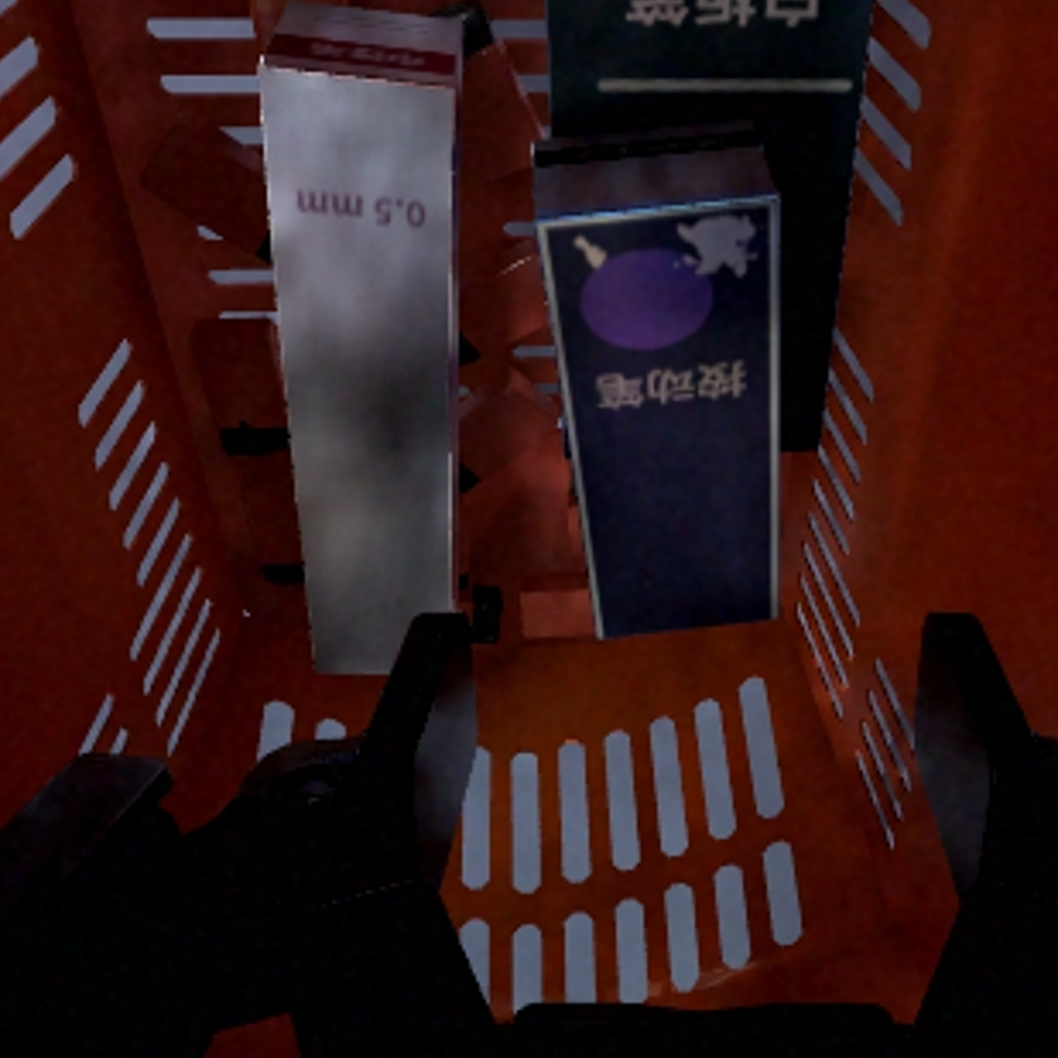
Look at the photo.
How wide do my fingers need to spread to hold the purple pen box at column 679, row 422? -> Approximately 52mm.
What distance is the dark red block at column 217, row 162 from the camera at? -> Approximately 320mm.
